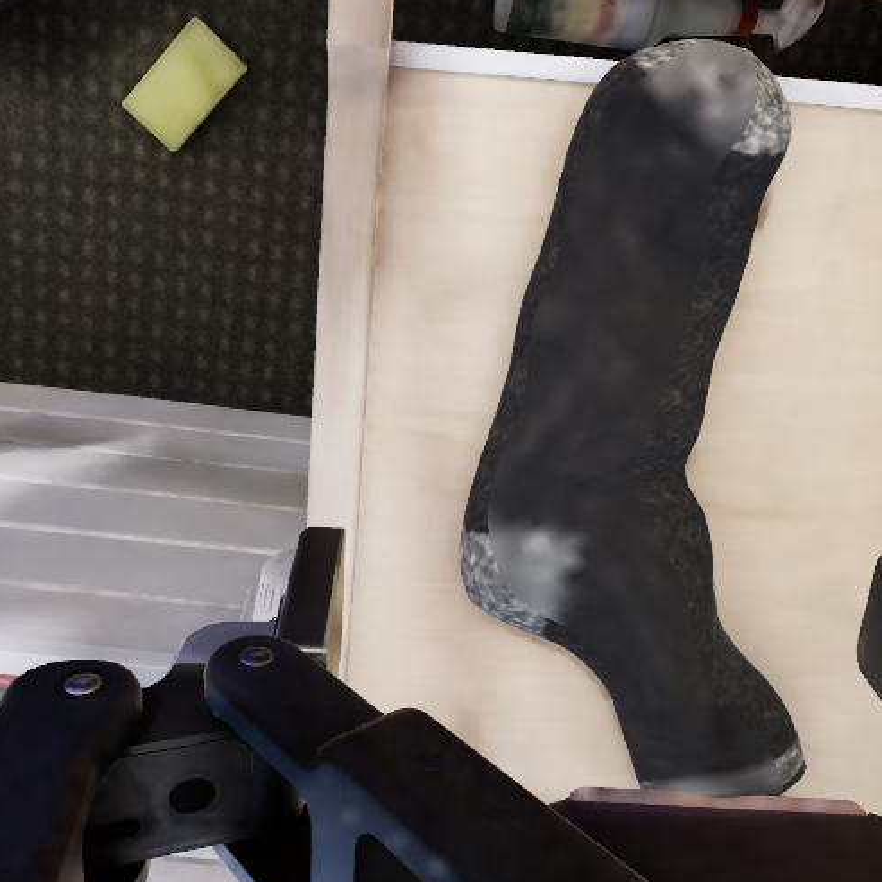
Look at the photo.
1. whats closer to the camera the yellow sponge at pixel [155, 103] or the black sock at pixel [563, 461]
black sock
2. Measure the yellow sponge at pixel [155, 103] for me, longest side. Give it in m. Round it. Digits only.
0.11
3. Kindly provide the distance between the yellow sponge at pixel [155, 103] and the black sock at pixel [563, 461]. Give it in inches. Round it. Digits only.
30
